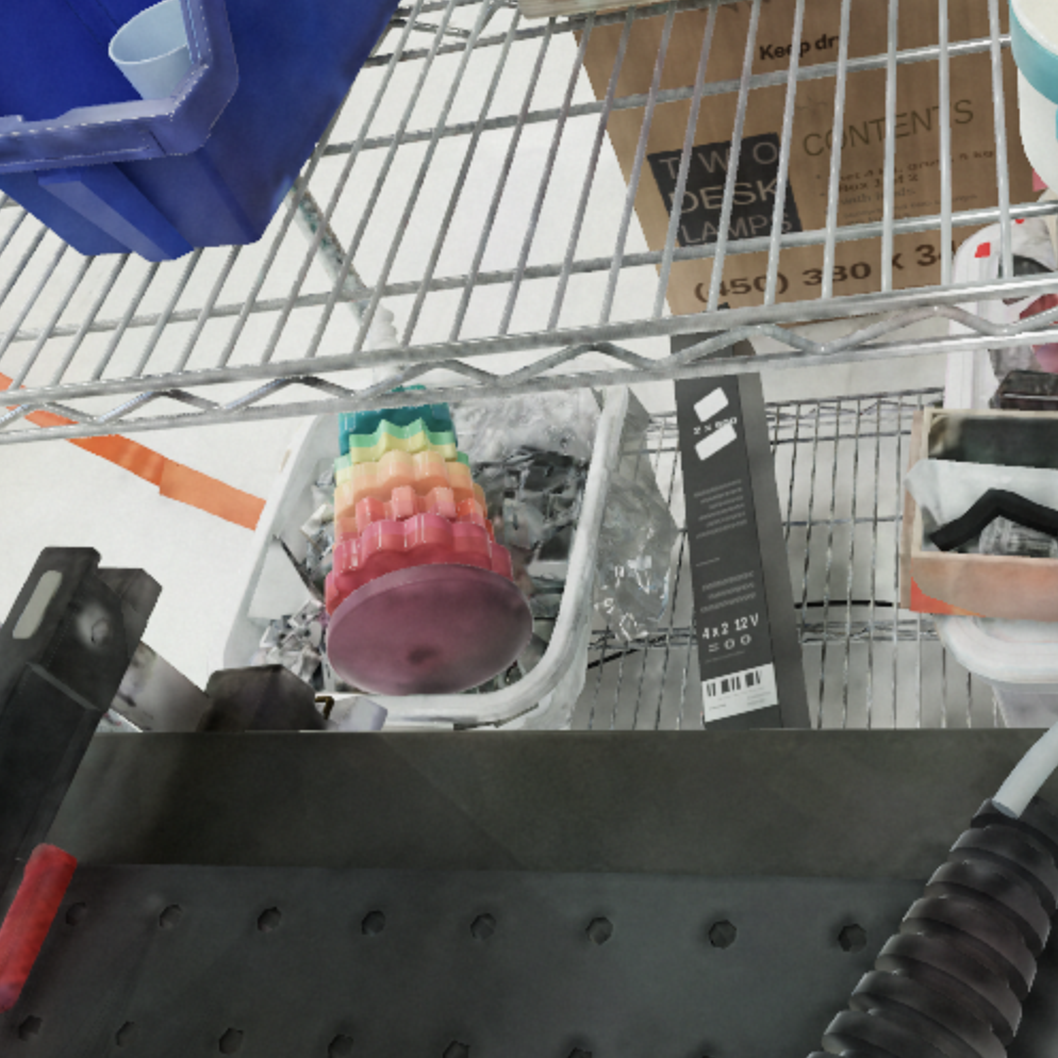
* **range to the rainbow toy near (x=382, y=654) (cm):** 86.7
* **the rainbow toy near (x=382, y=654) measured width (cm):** 15.4
